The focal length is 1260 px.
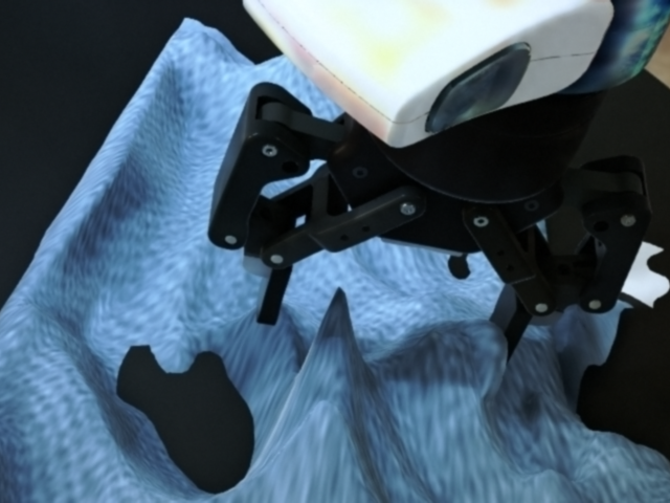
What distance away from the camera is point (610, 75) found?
34.7cm

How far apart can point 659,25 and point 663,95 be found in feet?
0.993

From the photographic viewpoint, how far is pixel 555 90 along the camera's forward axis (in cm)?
33.9

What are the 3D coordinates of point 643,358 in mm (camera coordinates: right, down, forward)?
(130, 45, 528)

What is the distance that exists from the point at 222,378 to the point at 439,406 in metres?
0.098

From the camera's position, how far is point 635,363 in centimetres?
52.7

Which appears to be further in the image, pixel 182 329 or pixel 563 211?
pixel 563 211

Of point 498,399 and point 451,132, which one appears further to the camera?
point 498,399

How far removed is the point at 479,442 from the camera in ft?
1.557

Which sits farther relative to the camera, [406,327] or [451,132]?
[406,327]

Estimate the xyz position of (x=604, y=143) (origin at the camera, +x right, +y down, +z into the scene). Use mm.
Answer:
(132, -53, 613)

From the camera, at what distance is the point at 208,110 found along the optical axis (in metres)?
0.622

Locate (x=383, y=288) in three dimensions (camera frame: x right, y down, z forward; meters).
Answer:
(0.021, 0.016, 0.541)

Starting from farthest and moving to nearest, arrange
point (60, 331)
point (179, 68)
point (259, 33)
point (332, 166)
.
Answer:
point (259, 33), point (179, 68), point (60, 331), point (332, 166)

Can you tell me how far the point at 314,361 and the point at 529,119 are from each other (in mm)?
151

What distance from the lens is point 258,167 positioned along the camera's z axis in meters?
0.417

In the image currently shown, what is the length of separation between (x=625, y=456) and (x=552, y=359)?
0.052 metres

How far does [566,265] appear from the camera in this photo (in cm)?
47.0

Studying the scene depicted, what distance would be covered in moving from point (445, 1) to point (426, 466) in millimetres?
215

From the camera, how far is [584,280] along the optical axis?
1.522 feet

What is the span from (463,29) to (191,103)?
1.080 ft

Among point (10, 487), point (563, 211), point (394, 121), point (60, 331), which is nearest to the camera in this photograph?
point (394, 121)

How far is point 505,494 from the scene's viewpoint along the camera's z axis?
0.470 m
